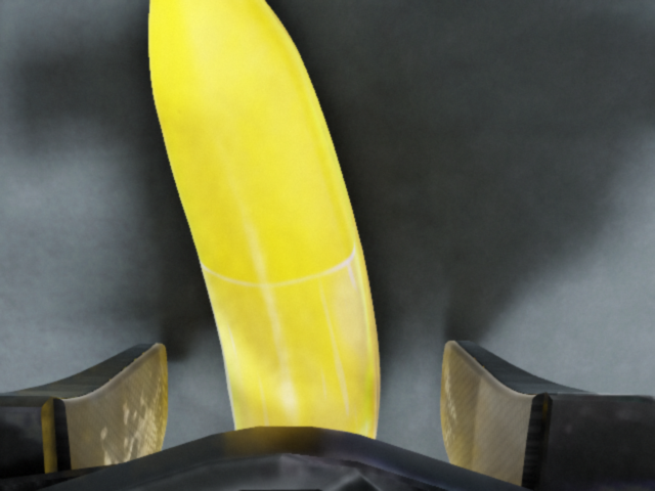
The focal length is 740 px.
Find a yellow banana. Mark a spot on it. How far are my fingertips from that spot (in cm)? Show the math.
Where the fingertips would meet: pixel (307, 386), depth ≈ 17.7 cm
Yellow banana: pixel (294, 184), depth ≈ 13.4 cm
Forward = object depth - fingertip depth = 13.4 - 17.7 = -4.3 cm
Right of the fingertips ≈ -0.1 cm
Down from the fingertips ≈ -4.5 cm
Distance = sqrt(forward^2 + right^2 + down^2) = sqrt((-4.3)^2 + (-0.1)^2 + (-4.5)^2) = 6.2 cm
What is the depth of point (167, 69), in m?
0.13
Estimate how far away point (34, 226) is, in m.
0.17
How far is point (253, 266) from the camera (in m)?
0.14
